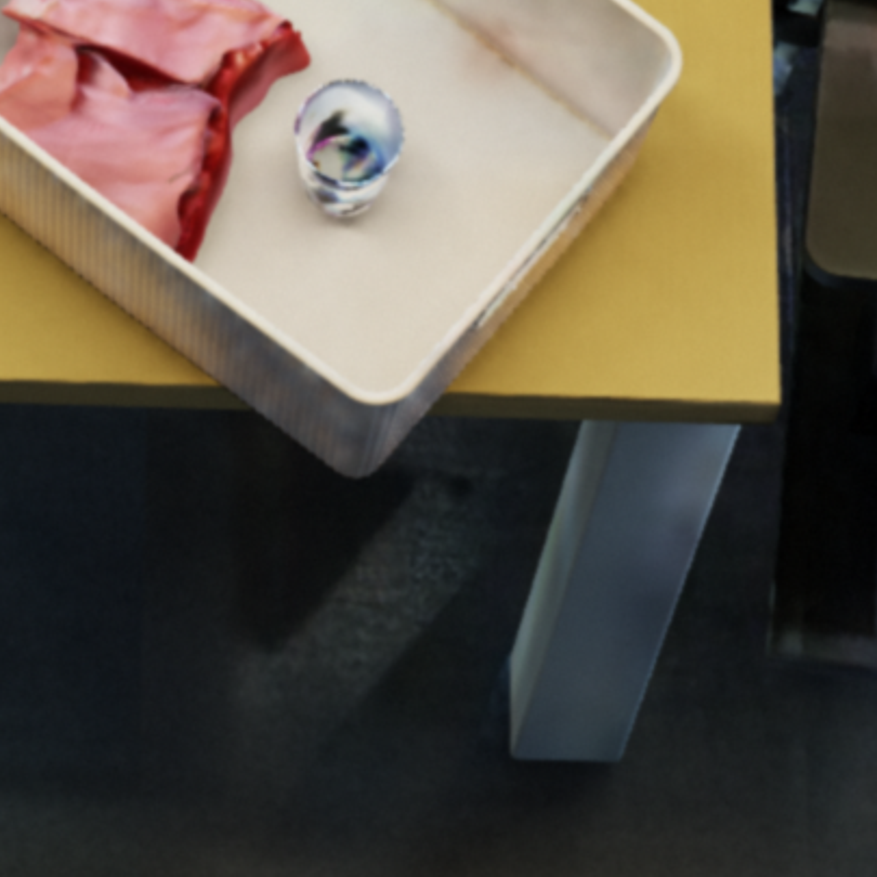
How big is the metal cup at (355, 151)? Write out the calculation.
Physical size ≈ 6.3 cm
Endpoints: (294, 121), (391, 169)
Apparent size = √((391 - 294)² + (169 - 121)²) = 108 px
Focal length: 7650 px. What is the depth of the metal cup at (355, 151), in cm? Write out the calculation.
Distance = focal length × physical size / apparent size = 7650 × 6.3 / 108 = 446.2 cm
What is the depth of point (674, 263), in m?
4.483
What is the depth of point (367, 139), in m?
4.472
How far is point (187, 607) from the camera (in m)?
5.141
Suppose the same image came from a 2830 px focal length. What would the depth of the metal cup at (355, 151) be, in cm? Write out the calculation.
Distance = focal length × physical size / apparent size = 2830 × 6.3 / 108 = 165.1 cm
